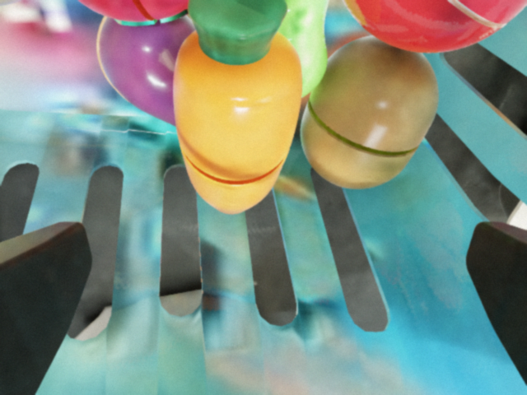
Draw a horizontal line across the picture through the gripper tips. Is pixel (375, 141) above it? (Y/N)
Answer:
Y
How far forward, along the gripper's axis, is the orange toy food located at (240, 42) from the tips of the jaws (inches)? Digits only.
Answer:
1.2
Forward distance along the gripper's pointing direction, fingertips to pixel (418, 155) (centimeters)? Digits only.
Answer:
8.7
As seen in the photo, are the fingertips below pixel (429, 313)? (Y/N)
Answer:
N
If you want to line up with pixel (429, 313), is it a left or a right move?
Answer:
right
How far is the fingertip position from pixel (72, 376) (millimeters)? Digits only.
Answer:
87
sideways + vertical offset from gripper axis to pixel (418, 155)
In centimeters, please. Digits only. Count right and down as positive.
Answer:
5.7, 2.5
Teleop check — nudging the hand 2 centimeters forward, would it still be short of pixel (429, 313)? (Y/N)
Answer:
Y
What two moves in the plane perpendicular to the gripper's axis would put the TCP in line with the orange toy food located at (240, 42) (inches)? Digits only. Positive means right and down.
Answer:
-0.3, -1.2
